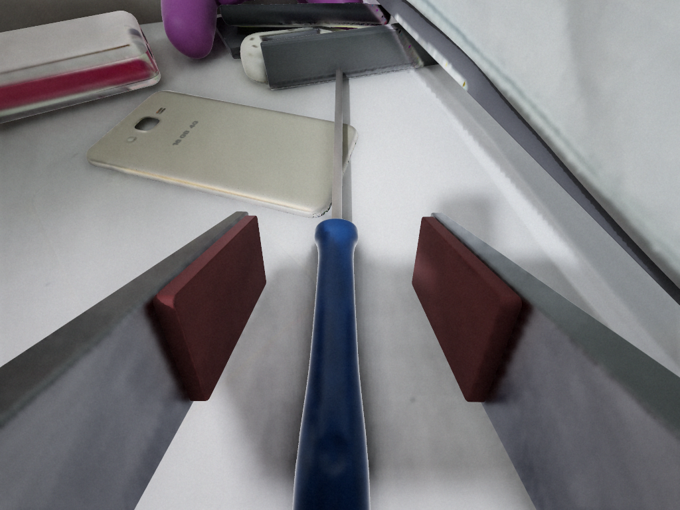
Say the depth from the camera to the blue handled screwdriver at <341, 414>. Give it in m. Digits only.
0.073

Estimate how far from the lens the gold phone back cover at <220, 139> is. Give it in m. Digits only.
0.156

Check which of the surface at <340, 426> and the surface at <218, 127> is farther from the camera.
surface at <218, 127>

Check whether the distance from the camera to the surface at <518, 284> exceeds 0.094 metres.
No

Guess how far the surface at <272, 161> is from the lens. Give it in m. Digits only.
0.147

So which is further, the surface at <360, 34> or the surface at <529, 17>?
surface at <360, 34>

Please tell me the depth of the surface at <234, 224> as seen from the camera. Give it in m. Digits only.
0.065

